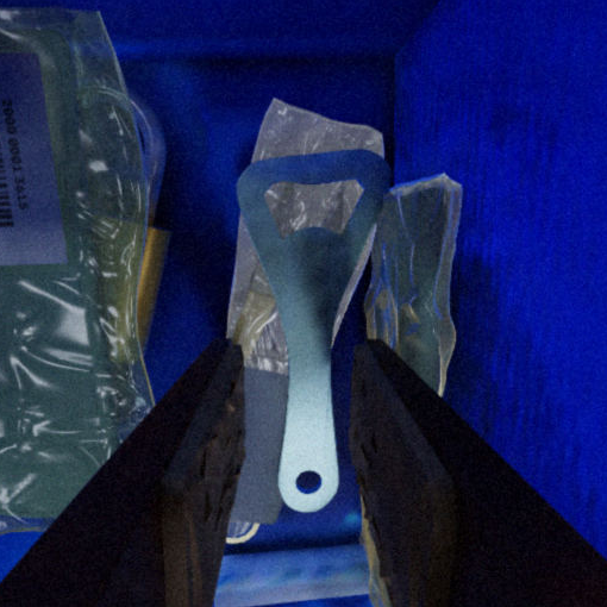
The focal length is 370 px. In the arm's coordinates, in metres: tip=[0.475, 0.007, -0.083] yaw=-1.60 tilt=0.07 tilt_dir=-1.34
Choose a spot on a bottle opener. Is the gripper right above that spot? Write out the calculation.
Bottle opener: pixel (300, 295)
Spot straight below the gripper: (291, 367)
Gap right in the image ≈ 0.003 m
Gap up in the image ≈ 0.017 m
Image right, in the arm's axes = (cos(yaw), sin(yaw)) = (cos(-1.60), sin(-1.60)) = (-0.029, -1.000)
Image up, in the arm's axes = (-sin(yaw), cos(yaw)) = (1.000, -0.029)
Move = gap right × image right + gap up × image up = 0.003 × (-0.029, -1.000) + 0.017 × (1.000, -0.029) = (0.017, -0.003) m
New position = tip + move = (0.475, 0.007) + (0.017, -0.003) = (0.492, 0.004) m
Length of the move = √(0.017² + (-0.003)²) = 0.017 m
Lined up (within 0.02 m)? 0.017 < 0.02, so yes
